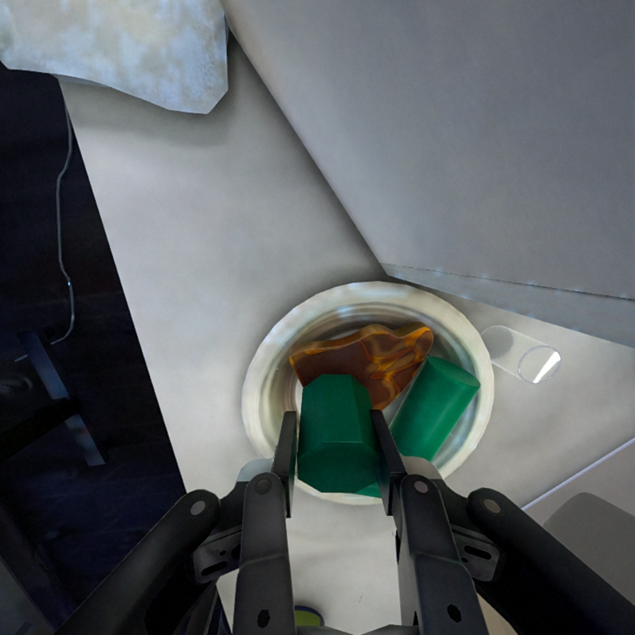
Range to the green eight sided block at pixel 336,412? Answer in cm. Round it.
11 centimetres

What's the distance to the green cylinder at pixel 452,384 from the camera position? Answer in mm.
120 millimetres

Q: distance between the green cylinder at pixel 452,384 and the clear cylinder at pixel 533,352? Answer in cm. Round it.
4 centimetres

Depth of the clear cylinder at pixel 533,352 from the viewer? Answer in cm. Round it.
12 centimetres

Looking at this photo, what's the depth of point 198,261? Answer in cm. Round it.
14 centimetres

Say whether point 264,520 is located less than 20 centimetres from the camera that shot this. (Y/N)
Y

